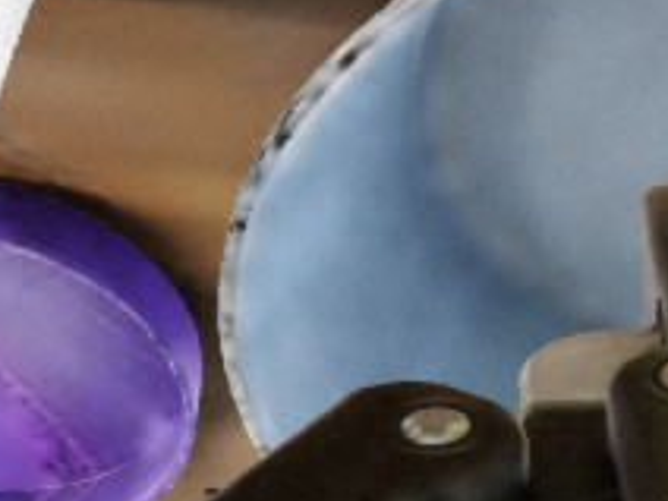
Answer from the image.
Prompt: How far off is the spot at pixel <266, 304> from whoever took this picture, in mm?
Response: Close to 278 millimetres.

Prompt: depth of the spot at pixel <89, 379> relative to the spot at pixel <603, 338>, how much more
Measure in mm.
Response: 230 millimetres farther.

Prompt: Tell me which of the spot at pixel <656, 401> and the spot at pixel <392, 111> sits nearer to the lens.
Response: That's the spot at pixel <656, 401>.

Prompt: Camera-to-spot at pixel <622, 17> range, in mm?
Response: Depth: 298 millimetres.

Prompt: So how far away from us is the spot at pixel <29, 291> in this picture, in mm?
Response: It's about 356 millimetres away.

